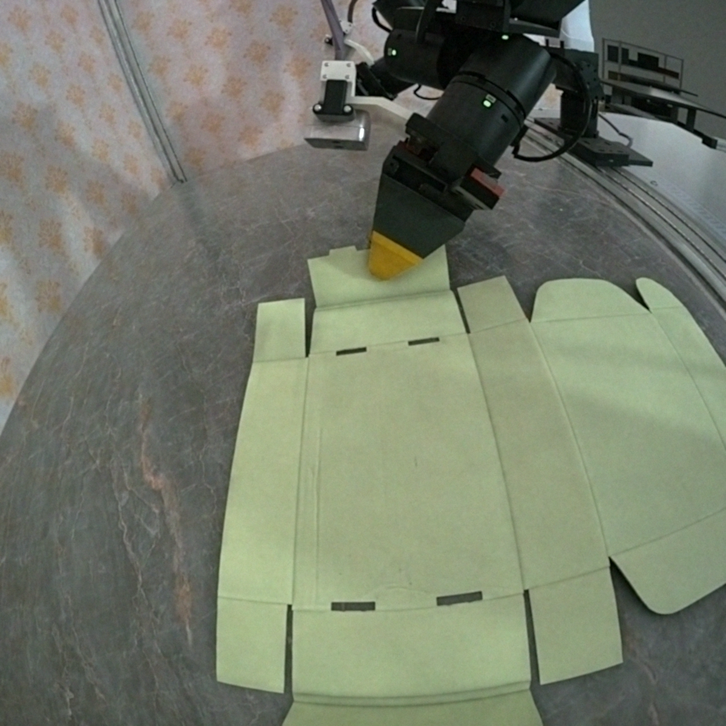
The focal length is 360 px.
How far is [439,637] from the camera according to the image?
11.3 cm

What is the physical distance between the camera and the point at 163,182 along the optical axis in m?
0.655

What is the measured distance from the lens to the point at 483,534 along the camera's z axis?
13.8 centimetres

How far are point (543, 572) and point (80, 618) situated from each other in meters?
0.255

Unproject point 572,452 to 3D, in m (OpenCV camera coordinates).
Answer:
(0.098, 0.042, 0.145)

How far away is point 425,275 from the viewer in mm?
241

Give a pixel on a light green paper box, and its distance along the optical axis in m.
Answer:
(462, 471), 0.159 m

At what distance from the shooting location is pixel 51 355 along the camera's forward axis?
31.1 centimetres

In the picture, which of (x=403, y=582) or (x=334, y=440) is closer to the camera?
(x=403, y=582)

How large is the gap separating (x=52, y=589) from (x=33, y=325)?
0.343 m

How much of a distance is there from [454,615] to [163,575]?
147mm

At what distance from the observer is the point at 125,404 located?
0.233 meters

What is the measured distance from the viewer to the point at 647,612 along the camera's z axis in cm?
9.4

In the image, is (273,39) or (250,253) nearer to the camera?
(250,253)

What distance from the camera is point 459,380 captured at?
192 millimetres

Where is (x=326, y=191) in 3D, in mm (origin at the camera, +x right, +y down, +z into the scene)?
(-45, -208, 401)

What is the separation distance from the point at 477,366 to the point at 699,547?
15.9 centimetres

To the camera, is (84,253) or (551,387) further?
(84,253)
